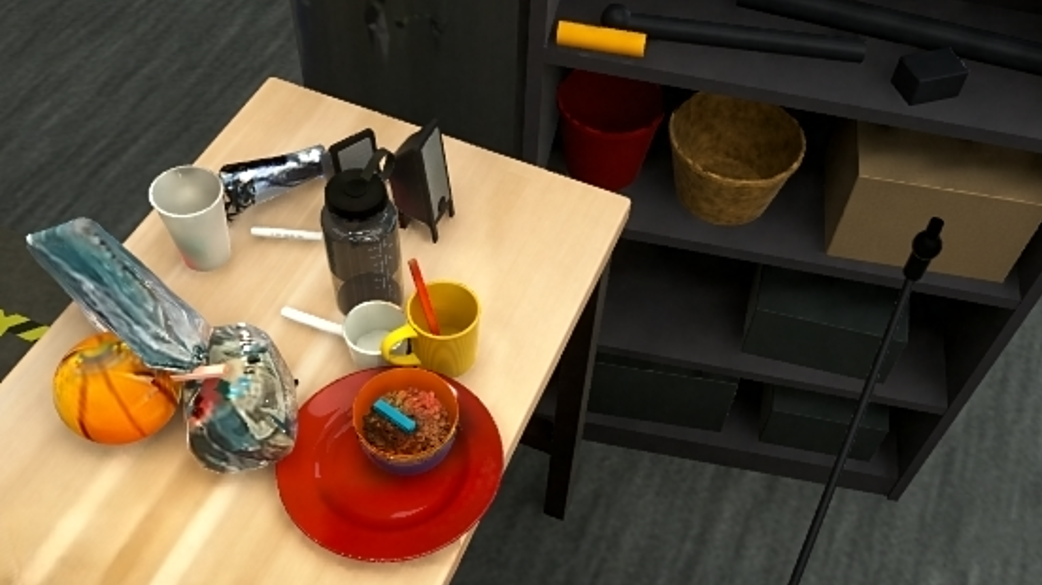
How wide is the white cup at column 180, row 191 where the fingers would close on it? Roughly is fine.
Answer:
~7 centimetres.
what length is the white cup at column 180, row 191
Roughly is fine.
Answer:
~14 centimetres.
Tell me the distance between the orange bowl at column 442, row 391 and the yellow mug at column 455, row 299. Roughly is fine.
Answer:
~13 centimetres.
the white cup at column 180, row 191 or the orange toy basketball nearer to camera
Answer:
The orange toy basketball.
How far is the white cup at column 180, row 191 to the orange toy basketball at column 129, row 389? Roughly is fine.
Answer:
~31 centimetres.
